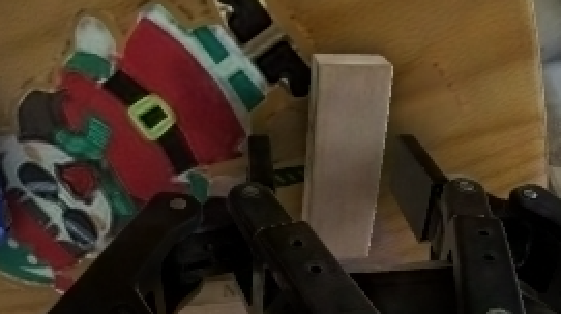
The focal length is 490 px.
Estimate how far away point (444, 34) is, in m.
0.16
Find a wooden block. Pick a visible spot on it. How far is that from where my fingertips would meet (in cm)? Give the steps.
Where the fingertips would meet: pixel (329, 157), depth ≈ 17.2 cm
Wooden block: pixel (344, 116), depth ≈ 15.6 cm
Forward = object depth - fingertip depth = 15.6 - 17.2 = -1.6 cm
Right of the fingertips ≈ 0.2 cm
Down from the fingertips ≈ -1.5 cm
Total distance = √(forward² + right² + down²) = √((-1.6)² + 0.2² + (-1.5)²) = 2.2 cm
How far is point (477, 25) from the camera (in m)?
0.16
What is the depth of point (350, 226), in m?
0.17
